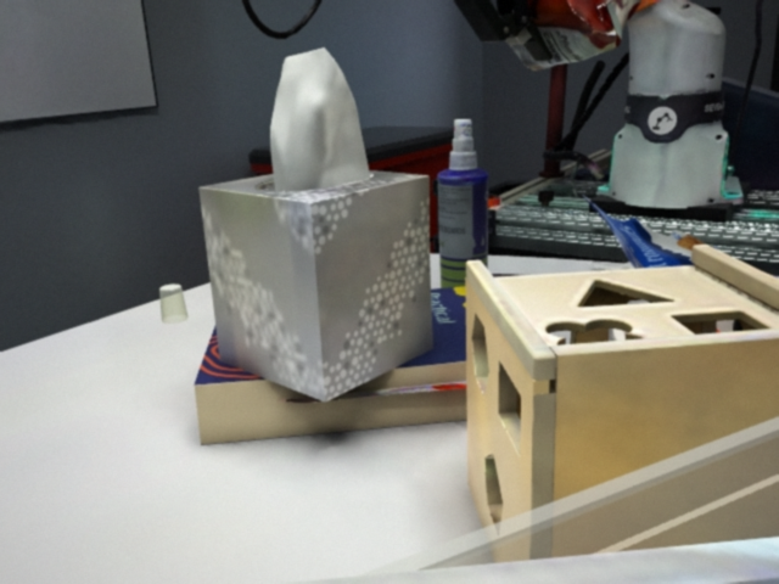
What's the actual width of the silver tissue box near (291, 263)?
Answer:
6.1 inches
Hey, which is nearer the camera, the purple spray bottle near (461, 209) or the silver tissue box near (291, 263)?
Answer:
the silver tissue box
